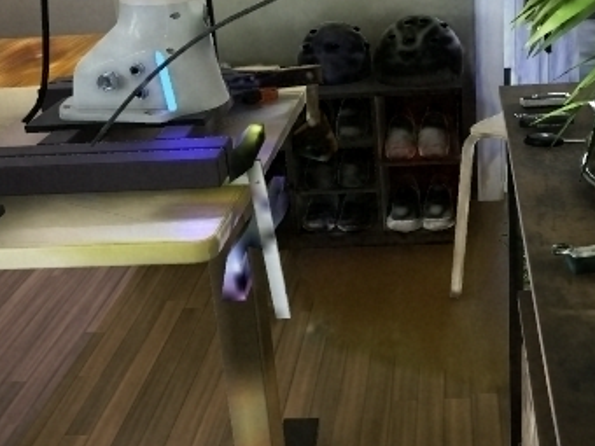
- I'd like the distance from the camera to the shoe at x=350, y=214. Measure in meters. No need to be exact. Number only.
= 2.8
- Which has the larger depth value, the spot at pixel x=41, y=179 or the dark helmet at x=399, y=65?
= dark helmet at x=399, y=65
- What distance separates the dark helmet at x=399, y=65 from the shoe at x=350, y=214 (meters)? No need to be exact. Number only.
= 0.5
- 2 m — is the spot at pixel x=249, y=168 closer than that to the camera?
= yep
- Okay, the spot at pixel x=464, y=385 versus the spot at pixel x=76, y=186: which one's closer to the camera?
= spot at pixel x=76, y=186
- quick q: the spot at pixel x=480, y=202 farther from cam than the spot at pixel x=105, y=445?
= yep
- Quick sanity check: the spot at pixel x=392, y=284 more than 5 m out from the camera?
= nope
